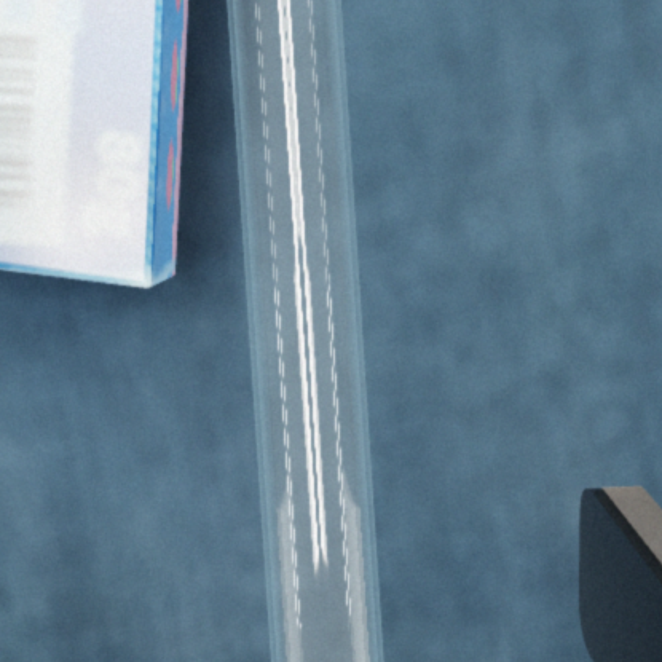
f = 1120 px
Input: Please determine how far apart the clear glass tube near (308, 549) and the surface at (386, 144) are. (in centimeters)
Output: 7.4 cm
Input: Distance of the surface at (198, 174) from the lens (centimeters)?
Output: 20.6 cm
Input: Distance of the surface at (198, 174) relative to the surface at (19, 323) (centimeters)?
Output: 4.3 cm
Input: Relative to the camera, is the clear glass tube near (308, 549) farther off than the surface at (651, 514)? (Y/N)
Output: Y
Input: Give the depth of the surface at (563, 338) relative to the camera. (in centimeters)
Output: 21.3 cm
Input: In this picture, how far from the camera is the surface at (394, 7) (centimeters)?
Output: 20.4 cm
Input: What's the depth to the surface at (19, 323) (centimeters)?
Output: 20.7 cm
